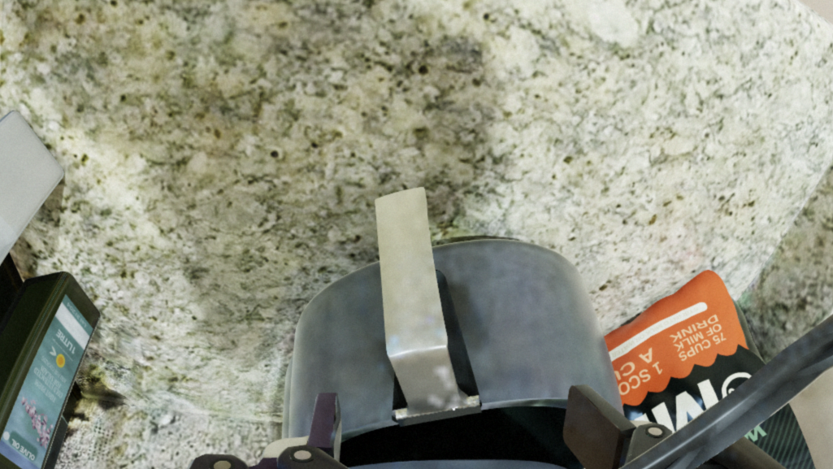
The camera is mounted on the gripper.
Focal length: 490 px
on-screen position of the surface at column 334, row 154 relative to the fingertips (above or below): above
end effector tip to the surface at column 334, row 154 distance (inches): 8.9
